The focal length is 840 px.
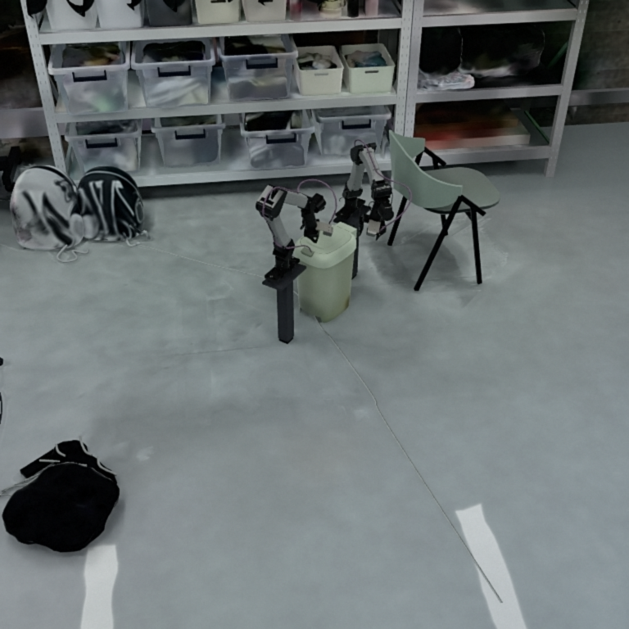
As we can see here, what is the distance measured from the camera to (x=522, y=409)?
3651mm

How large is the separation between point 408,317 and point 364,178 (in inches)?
56.13

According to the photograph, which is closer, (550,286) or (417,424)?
(417,424)

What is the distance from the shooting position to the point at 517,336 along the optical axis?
4.049m

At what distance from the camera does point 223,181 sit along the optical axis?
5242 mm

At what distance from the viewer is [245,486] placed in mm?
3311

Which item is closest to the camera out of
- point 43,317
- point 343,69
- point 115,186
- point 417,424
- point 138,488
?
point 138,488

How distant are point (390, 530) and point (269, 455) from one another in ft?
1.972

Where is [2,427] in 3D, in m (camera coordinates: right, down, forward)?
(-1.325, 0.482, 3.558)

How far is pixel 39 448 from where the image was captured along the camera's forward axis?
3.467 m

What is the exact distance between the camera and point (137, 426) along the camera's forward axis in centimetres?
356.8

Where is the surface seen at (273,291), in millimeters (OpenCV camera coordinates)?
(-210, -116, 4327)

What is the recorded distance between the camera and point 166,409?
364.6 cm

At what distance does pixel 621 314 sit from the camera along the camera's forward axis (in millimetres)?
4188

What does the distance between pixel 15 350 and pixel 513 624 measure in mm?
2526

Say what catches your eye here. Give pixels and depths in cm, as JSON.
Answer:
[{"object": "bag", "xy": [70, 493], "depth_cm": 314.4}, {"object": "cream bin", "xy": [310, 63], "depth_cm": 487.0}, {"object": "black rucksack", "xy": [123, 220], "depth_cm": 460.6}, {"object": "pale green chair", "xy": [451, 187], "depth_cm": 395.1}]

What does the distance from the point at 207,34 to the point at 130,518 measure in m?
2.597

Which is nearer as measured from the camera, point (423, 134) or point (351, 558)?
point (351, 558)
